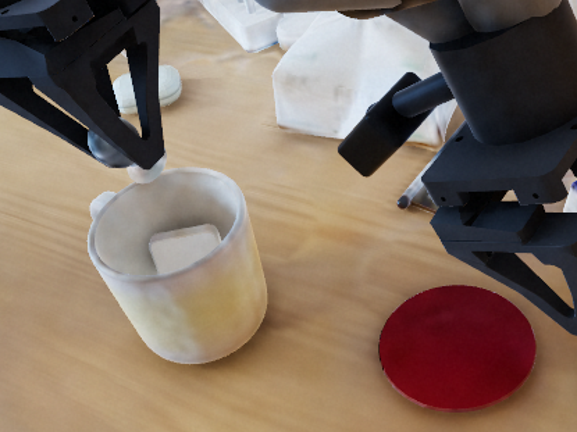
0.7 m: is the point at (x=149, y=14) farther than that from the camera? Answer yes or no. no
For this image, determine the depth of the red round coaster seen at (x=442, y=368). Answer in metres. around 0.425 m
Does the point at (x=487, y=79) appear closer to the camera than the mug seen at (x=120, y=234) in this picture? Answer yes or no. yes
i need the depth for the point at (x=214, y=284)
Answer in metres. around 0.418 m
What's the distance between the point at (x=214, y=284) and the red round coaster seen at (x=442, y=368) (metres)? around 0.130 m
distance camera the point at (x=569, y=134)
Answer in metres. around 0.298 m
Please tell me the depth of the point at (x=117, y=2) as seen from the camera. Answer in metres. around 0.355 m
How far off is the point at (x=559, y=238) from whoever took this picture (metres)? around 0.299 m
